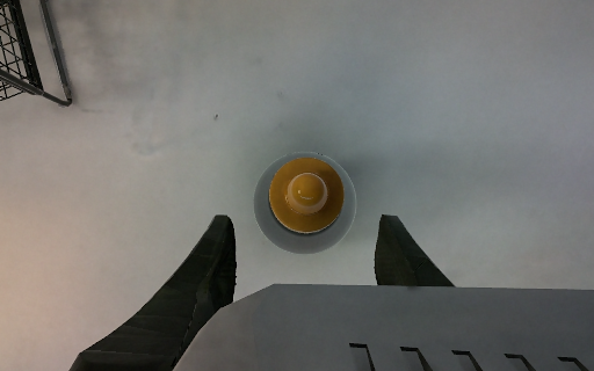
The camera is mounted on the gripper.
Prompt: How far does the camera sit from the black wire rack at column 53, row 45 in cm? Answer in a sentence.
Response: In camera coordinates, the black wire rack at column 53, row 45 has a depth of 35.4 cm.

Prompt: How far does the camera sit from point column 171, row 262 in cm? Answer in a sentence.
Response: In camera coordinates, point column 171, row 262 has a depth of 34.5 cm.

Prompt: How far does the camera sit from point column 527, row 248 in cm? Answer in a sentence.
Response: In camera coordinates, point column 527, row 248 has a depth of 34.5 cm.

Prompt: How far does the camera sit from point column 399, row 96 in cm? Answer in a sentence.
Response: In camera coordinates, point column 399, row 96 has a depth of 35.4 cm.

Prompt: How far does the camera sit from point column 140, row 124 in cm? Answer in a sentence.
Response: In camera coordinates, point column 140, row 124 has a depth of 35.3 cm.

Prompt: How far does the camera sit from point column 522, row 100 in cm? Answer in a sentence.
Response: In camera coordinates, point column 522, row 100 has a depth of 35.4 cm.

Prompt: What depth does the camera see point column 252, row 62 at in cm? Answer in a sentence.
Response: In camera coordinates, point column 252, row 62 has a depth of 35.7 cm.

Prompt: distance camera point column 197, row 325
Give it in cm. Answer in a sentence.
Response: The camera's distance to point column 197, row 325 comes out to 10.8 cm.

